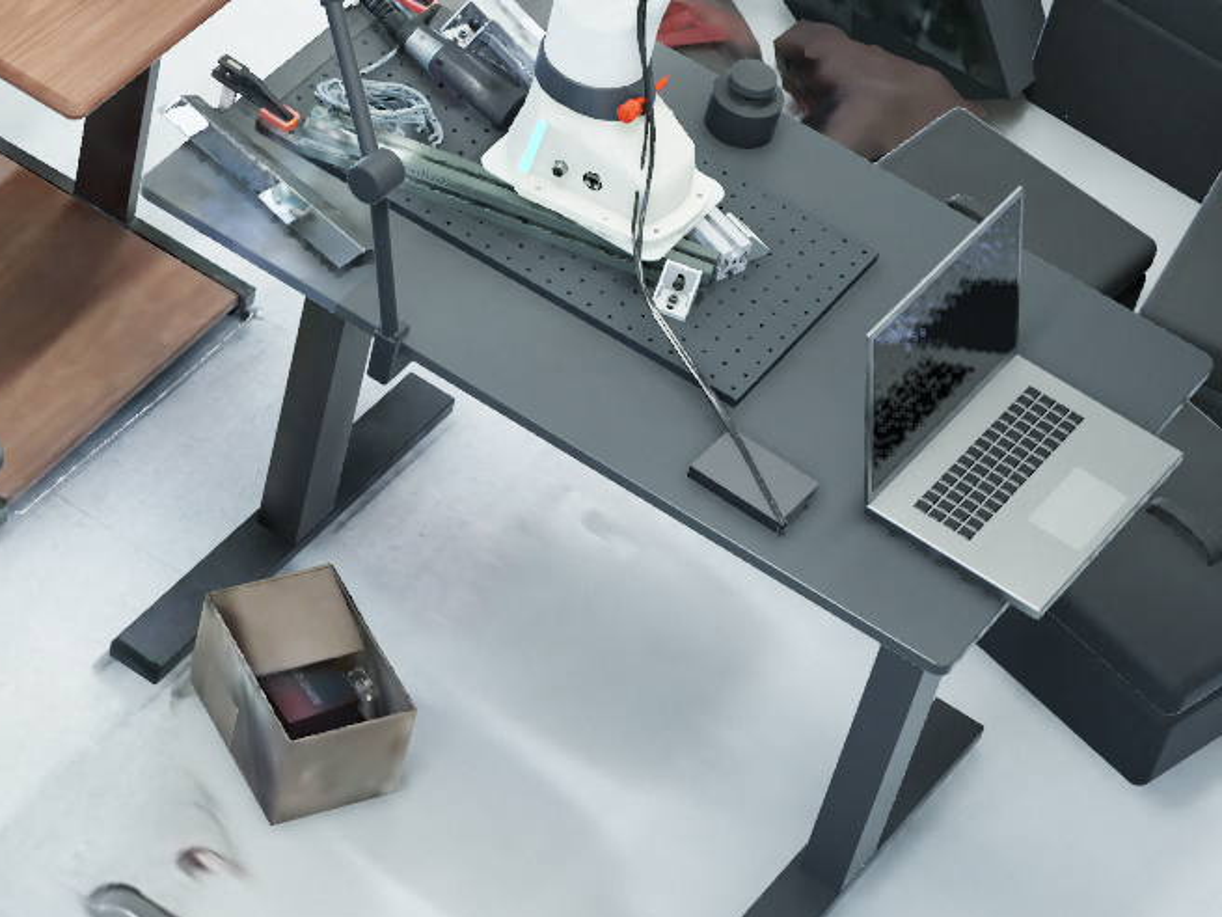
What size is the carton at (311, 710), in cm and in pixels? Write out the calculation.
Physical size ≈ 27.9 cm
Opposite edges: (242, 585), (362, 801)
Size in the image = √((362 - 242)² + (801 - 585)²) = 247 px
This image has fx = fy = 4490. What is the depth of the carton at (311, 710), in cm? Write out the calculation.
Depth = focal length · physical size / size in the image = 4490 · 27.9 / 247 = 507.2 cm
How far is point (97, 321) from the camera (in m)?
5.46
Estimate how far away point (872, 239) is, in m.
4.83
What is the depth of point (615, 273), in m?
4.70
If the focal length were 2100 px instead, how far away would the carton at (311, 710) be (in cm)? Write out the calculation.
Depth = focal length · physical size / size in the image = 2100 · 27.9 / 247 = 237.2 cm
